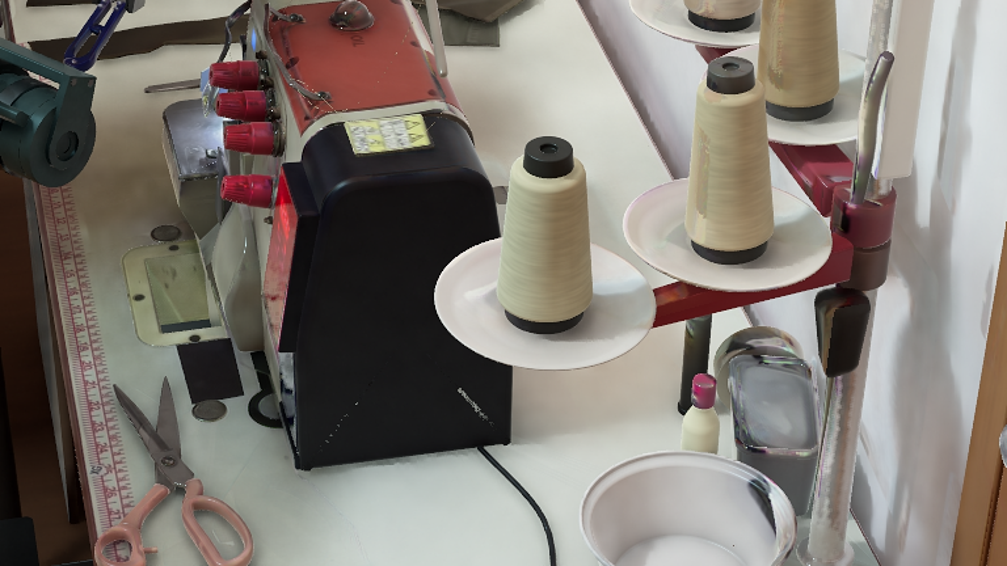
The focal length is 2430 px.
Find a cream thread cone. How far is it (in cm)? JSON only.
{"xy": [733, 195], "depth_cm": 144.2}
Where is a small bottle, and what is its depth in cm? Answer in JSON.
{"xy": [699, 430], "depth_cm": 166.4}
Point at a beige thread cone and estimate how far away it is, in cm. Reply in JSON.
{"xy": [561, 278], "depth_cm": 138.4}
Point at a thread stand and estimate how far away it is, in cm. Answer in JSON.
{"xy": [864, 201], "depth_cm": 149.5}
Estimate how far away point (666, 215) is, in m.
1.51
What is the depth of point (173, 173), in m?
1.91
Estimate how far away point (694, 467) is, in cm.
167.2
